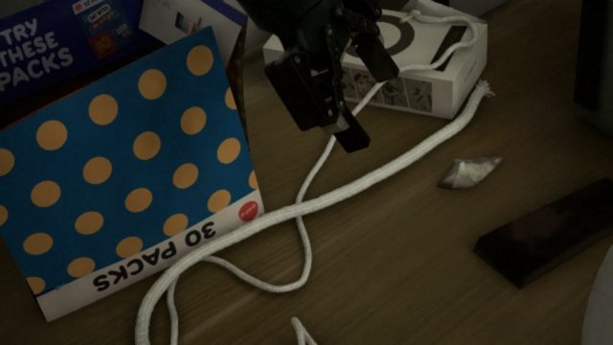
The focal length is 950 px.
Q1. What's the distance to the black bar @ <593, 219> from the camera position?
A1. 89.6 centimetres

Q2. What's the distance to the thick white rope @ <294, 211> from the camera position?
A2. 95.4 centimetres

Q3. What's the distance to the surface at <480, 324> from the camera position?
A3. 84.0 centimetres

